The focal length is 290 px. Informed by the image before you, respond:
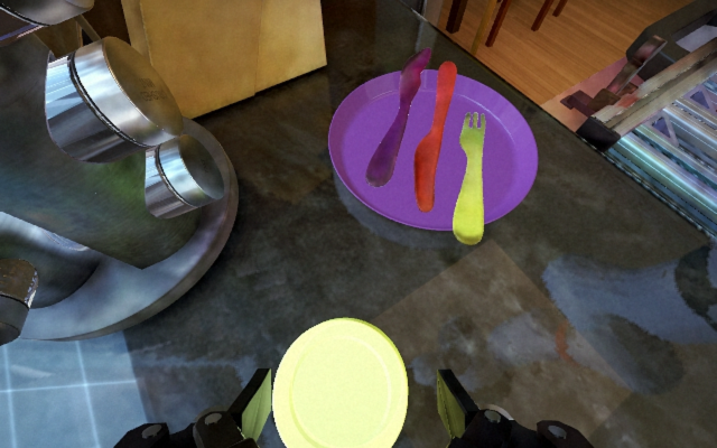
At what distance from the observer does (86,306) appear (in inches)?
7.34

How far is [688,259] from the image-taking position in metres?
0.230

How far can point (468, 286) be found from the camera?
22.0 centimetres

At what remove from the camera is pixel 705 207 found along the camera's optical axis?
271 millimetres

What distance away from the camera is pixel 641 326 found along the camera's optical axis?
0.680 ft

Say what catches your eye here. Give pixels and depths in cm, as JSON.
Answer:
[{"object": "spice rack jar", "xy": [85, 104], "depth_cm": 11.1}, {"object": "lime green cup", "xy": [327, 363], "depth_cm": 12.1}, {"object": "red orange utensil", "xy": [422, 159], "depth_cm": 25.9}, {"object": "lime green utensil", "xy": [472, 145], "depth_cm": 26.4}, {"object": "purple utensil", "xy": [382, 160], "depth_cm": 26.0}]

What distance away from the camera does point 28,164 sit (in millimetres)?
111

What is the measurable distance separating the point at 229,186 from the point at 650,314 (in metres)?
0.332

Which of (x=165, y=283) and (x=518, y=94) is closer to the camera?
(x=165, y=283)

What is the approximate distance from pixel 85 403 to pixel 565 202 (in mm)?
391

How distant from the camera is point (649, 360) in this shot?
198 millimetres

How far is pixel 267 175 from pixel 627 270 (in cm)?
31.1

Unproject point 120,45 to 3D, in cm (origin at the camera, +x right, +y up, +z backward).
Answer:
(-10.1, 7.6, -12.1)

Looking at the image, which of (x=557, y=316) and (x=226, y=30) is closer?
(x=557, y=316)

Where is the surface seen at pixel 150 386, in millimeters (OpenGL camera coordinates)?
(-138, -108, -189)

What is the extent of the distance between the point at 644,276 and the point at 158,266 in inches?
14.36

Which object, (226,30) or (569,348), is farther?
(226,30)

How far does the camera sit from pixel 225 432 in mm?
96
